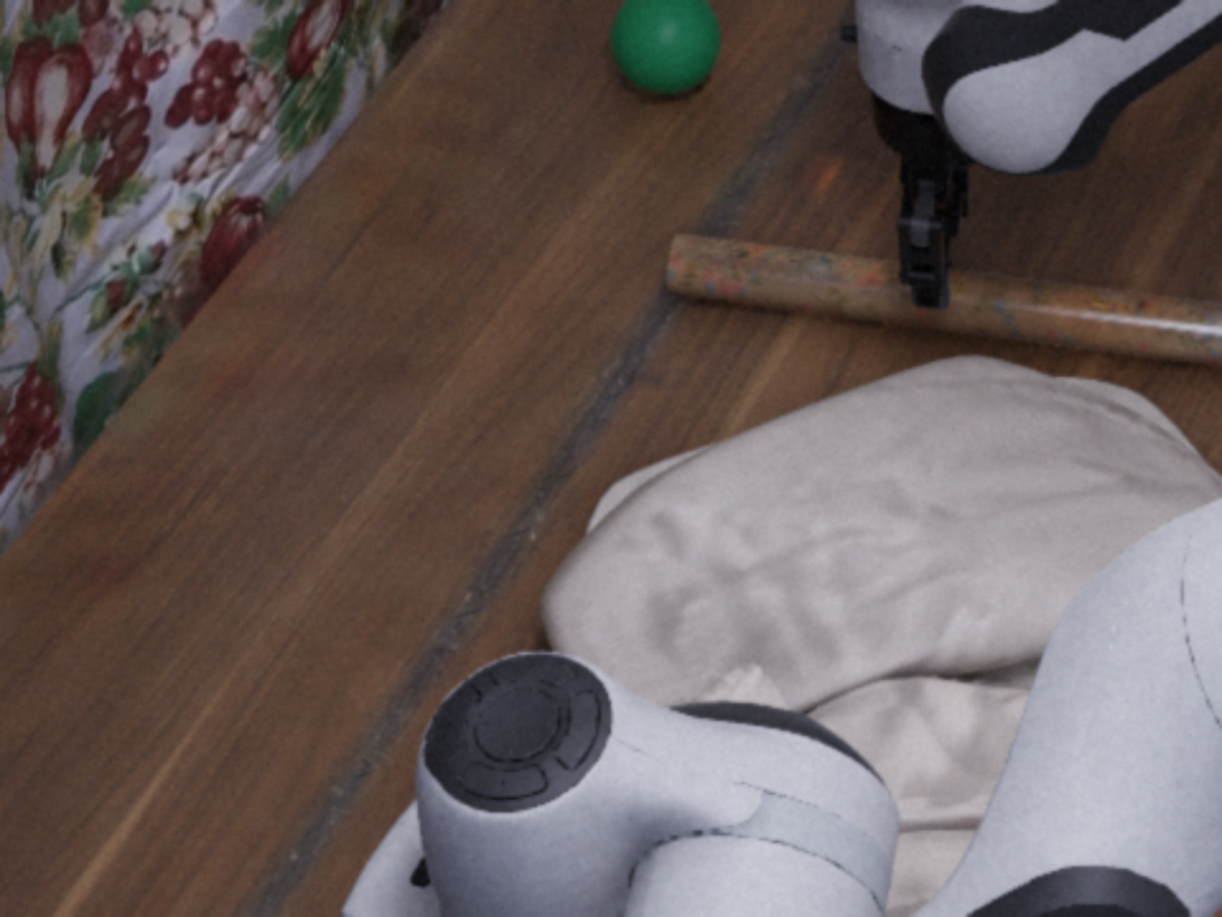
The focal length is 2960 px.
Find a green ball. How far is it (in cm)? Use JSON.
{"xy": [673, 34], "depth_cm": 189.4}
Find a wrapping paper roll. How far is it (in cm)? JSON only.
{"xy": [981, 312], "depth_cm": 178.6}
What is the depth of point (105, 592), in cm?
172.3
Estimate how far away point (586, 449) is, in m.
1.773
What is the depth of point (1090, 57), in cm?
142.5
